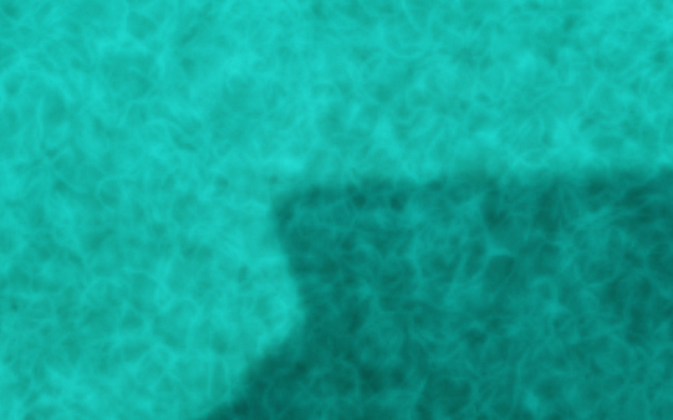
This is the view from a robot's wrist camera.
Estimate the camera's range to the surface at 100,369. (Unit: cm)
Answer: 9.1 centimetres
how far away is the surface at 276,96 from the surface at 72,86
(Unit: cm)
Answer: 1.3 centimetres
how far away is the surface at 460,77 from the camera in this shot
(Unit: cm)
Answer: 9.6 centimetres
